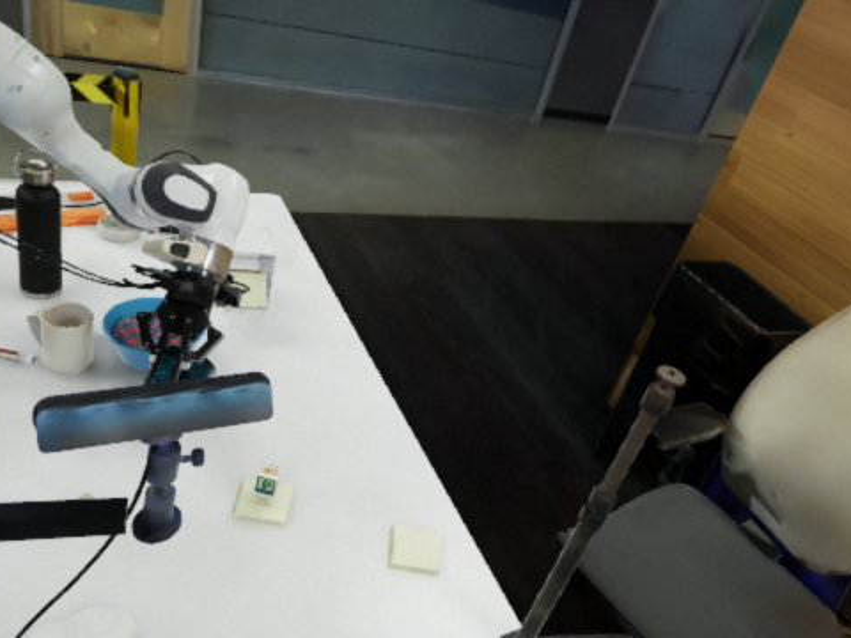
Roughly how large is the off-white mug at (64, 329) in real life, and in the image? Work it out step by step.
True size ≈ 12.2 cm
Edge pixels: (55, 304), (79, 370)
Apparent size = √((79 − 55)² + (370 − 304)²) = 70 px
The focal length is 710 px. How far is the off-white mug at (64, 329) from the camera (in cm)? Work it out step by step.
Depth = focal length × true size ÷ apparent size = 710 × 12.2 ÷ 70 = 123.7 cm
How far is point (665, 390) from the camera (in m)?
0.79
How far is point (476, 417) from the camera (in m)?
2.71
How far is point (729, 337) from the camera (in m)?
2.01
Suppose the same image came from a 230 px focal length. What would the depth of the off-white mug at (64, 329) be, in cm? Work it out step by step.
Depth = focal length × true size ÷ apparent size = 230 × 12.2 ÷ 70 = 40.1 cm
